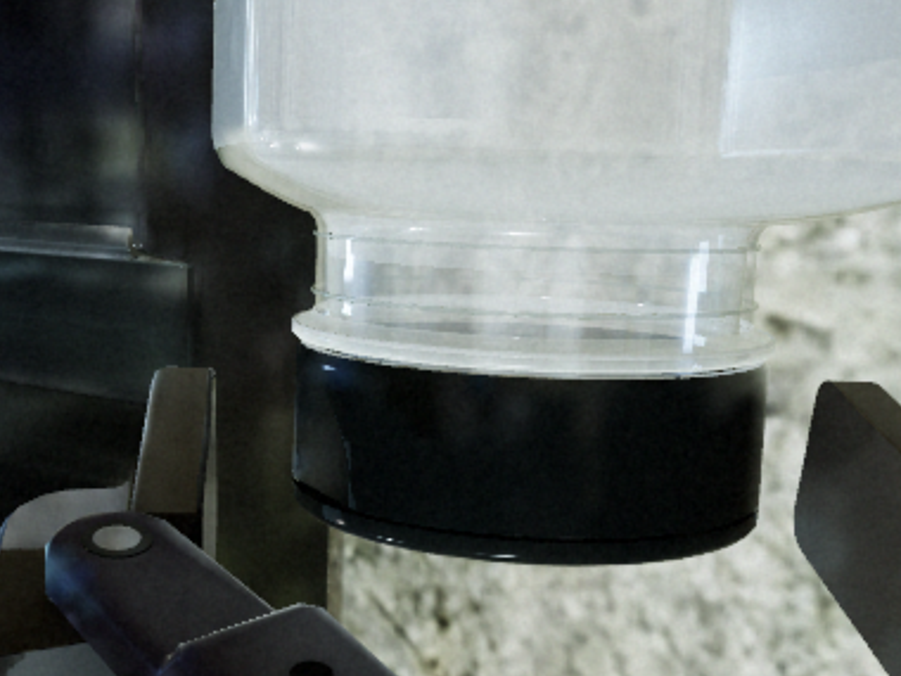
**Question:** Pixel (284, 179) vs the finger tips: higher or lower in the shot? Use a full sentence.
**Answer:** Pixel (284, 179) is higher in the shot.

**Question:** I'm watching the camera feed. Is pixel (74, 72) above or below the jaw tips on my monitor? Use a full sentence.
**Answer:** Pixel (74, 72) appears above the jaw tips in the image.

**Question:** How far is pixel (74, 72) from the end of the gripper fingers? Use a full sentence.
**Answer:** Measured from the fingertips, pixel (74, 72) is 16.0 centimeters away.

